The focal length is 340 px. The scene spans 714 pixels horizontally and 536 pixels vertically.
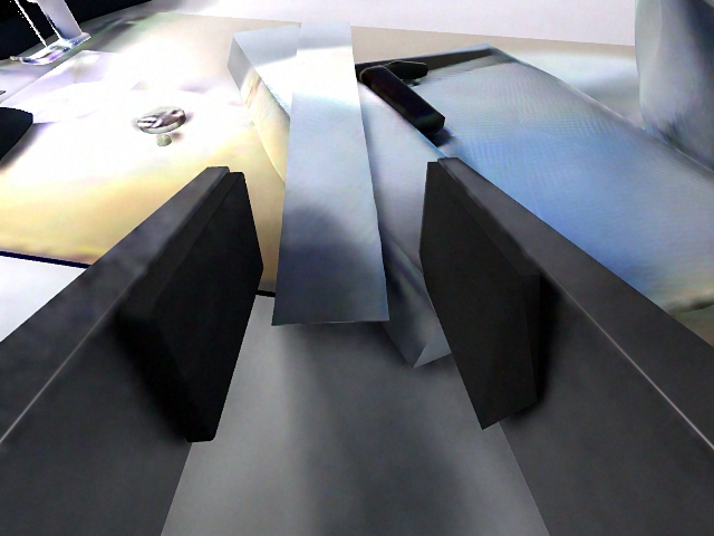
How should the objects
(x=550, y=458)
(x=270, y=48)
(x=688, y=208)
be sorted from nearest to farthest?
(x=550, y=458) < (x=688, y=208) < (x=270, y=48)

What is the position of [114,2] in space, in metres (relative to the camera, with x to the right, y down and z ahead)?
(-0.144, -0.157, 0.199)

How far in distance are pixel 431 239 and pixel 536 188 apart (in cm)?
5.5

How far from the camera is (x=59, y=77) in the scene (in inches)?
5.98

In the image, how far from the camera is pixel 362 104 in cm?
11.4

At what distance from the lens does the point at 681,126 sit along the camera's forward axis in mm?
96

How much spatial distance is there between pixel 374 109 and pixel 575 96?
77mm

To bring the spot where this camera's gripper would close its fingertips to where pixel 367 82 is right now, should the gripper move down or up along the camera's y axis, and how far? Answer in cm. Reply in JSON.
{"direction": "up", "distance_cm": 5.8}

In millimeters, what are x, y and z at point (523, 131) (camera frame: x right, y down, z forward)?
(56, -46, 113)

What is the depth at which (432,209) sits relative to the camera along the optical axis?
6.3 centimetres

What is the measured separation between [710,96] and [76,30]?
223 mm

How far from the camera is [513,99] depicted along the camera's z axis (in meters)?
0.125

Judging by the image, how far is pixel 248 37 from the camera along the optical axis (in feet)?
0.481

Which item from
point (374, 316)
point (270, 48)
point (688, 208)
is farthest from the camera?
point (270, 48)

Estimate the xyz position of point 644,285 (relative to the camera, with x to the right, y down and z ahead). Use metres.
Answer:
(0.067, 0.004, 0.078)

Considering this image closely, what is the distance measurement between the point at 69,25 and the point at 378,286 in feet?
0.586

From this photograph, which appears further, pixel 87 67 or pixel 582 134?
pixel 87 67

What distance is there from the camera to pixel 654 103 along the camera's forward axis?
0.103 metres

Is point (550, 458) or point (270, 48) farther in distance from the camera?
point (270, 48)

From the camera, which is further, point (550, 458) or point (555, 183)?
point (555, 183)

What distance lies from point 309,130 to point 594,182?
0.085 m

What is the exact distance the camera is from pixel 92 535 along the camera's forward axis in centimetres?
2.6

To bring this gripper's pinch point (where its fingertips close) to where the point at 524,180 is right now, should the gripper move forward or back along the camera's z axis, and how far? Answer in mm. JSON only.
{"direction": "forward", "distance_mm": 29}

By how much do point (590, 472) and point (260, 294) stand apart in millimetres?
73

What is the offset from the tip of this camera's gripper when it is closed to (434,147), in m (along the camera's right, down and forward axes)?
(0.027, -0.025, 0.028)

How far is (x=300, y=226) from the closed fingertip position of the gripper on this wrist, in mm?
11

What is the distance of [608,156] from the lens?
4.06 inches
